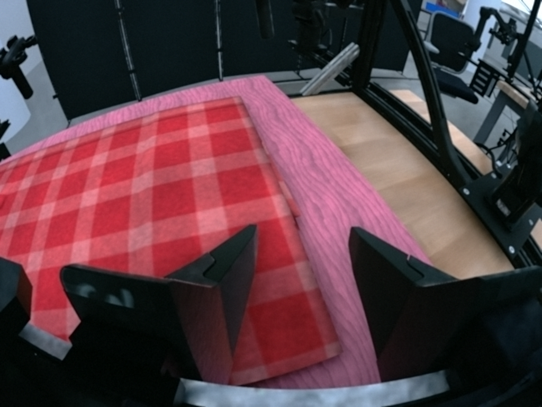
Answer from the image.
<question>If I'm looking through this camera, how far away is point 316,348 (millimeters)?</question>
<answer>93</answer>
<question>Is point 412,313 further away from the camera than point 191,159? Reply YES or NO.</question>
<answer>NO</answer>
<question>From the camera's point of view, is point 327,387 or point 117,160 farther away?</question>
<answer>point 117,160</answer>
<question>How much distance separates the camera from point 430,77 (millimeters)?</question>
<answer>289</answer>
